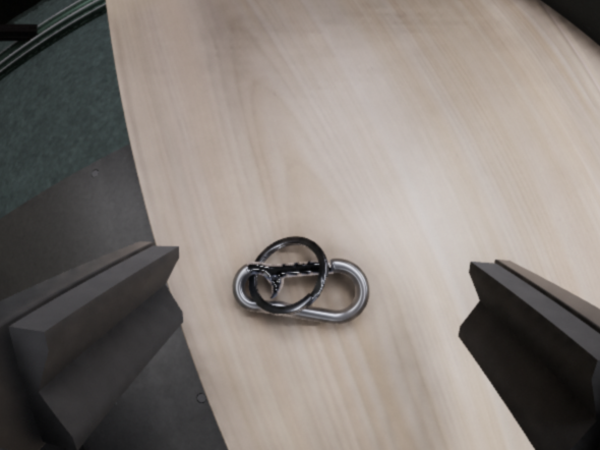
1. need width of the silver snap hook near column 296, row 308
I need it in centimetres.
About 2.8 cm across.
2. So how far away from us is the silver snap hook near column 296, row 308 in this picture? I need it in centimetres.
Somewhere near 13.0 cm.
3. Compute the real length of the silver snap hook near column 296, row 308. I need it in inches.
It measures roughly 1.8 in.
